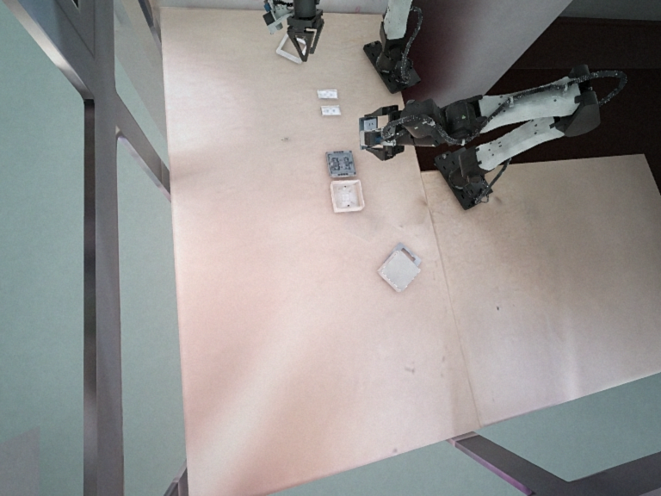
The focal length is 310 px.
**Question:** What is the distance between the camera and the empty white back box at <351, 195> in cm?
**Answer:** Approximately 95 cm

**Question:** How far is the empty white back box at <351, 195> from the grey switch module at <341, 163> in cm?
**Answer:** Approximately 10 cm

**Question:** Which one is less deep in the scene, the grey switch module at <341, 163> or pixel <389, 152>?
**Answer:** Pixel <389, 152>

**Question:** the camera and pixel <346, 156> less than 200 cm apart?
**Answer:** Yes

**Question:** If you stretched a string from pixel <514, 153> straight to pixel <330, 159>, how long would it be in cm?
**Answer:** Approximately 50 cm

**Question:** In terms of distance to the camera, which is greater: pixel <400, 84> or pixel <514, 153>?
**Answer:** Pixel <400, 84>

